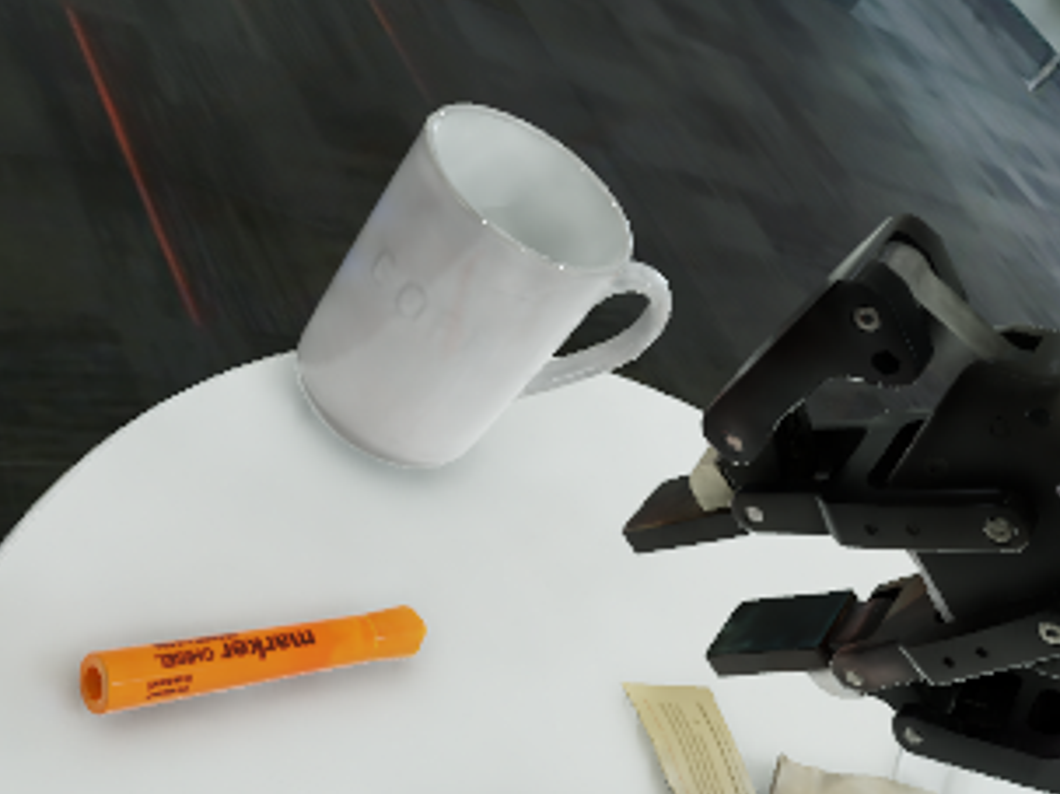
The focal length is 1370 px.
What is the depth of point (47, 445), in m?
1.42
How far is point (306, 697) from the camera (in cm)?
45.3
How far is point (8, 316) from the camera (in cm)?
149.9
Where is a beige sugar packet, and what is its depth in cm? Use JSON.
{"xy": [687, 718], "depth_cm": 55.4}
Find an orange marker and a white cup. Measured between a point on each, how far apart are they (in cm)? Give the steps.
Orange marker: pixel (320, 645), depth: about 44.9 cm
White cup: pixel (435, 372), depth: about 51.2 cm
Offset in the image plane: about 9.7 cm
Depth offset = 51.2 - 44.9 = 6.3 cm
Straight-line distance = sqrt(offset in the image plane^2 + depth offset^2) = sqrt(9.7^2 + 6.3^2) = 11.6 cm
